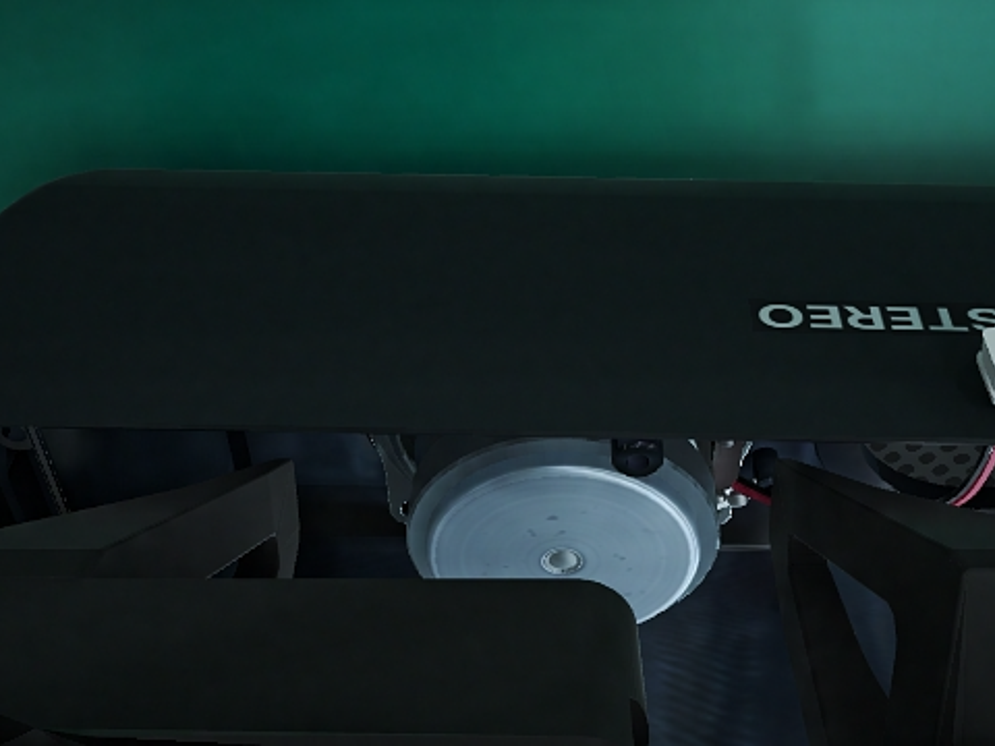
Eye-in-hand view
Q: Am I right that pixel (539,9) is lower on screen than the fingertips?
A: No.
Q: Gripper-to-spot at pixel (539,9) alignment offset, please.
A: Shift 1 mm to the right and 74 mm up.
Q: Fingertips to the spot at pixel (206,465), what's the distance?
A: The fingertips are 57 mm from the spot at pixel (206,465).
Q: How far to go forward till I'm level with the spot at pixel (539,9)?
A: Roughly 7 mm.
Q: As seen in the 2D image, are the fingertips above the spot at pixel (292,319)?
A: No.
